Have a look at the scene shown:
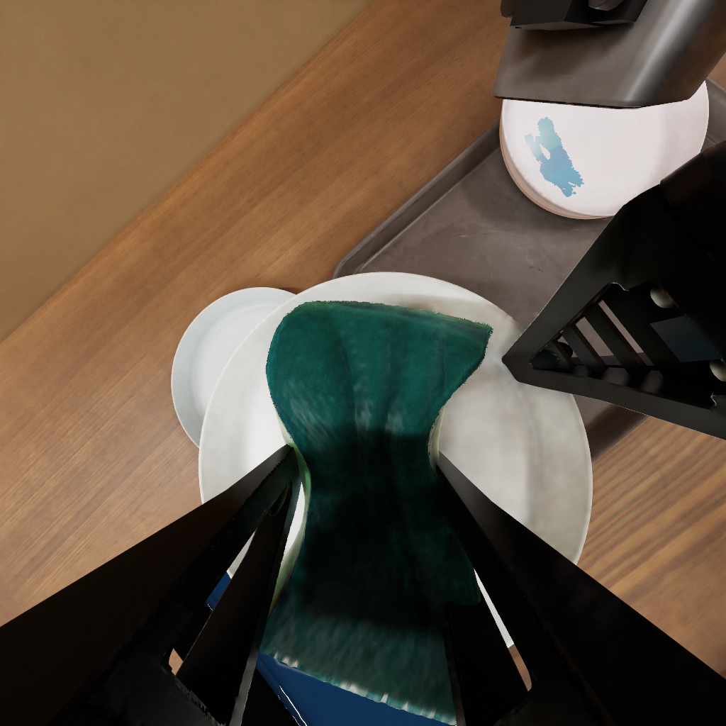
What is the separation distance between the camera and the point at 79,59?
185 mm

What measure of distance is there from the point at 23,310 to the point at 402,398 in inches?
19.09

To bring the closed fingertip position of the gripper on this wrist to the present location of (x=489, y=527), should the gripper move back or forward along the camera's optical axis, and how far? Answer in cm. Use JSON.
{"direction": "back", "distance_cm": 4.7}

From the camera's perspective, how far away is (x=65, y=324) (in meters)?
0.284

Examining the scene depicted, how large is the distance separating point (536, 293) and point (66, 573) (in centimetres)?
60.3

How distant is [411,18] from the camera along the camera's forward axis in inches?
10.56

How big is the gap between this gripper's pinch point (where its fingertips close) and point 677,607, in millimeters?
352

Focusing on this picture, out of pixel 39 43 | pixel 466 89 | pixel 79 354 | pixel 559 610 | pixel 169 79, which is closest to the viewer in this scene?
pixel 559 610

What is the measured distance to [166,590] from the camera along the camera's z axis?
34 mm

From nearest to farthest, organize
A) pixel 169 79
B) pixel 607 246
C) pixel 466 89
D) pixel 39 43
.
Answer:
pixel 607 246
pixel 39 43
pixel 169 79
pixel 466 89

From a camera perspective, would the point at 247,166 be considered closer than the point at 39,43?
No

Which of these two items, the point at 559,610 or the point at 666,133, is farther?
the point at 666,133

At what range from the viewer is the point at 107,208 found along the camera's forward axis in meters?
0.261

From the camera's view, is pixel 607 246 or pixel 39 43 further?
pixel 39 43

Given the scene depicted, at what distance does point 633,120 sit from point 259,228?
0.396 metres

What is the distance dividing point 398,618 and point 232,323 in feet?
0.898

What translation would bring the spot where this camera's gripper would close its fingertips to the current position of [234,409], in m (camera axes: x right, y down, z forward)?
(-0.073, -0.011, 0.036)

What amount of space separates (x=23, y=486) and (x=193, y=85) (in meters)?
0.493

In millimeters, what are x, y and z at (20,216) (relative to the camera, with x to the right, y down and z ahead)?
(-337, -144, 225)

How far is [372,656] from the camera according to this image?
0.216ft

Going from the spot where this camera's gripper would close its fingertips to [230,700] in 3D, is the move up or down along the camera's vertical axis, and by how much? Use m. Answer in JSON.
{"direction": "down", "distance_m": 0.039}

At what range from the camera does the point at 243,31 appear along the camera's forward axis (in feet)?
0.749

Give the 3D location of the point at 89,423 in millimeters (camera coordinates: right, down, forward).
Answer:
(-325, 72, 271)

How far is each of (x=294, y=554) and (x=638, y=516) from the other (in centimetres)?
32.0

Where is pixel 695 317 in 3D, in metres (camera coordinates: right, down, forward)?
(0.073, -0.010, 0.050)

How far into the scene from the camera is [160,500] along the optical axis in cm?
25.7

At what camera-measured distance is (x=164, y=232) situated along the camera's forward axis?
28.0 cm
